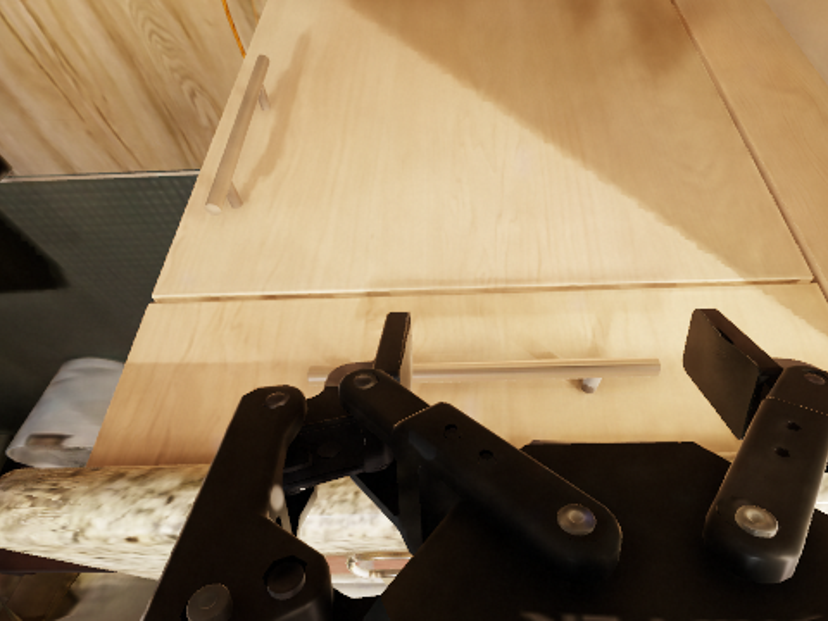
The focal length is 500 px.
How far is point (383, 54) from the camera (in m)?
0.522
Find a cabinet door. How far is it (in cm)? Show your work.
Pixel: (326, 128)
Edge pixels: (207, 152), (739, 135)
Size in the image = sqrt((739 - 207)^2 + (152 - 135)^2) = 532 px
Actual size ≈ 46.3 cm
Distance = focal length * actual size / size in the image = 500 * 46.3 / 532 = 43.5 cm
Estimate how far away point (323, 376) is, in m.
0.284
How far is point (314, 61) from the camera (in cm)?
52.0
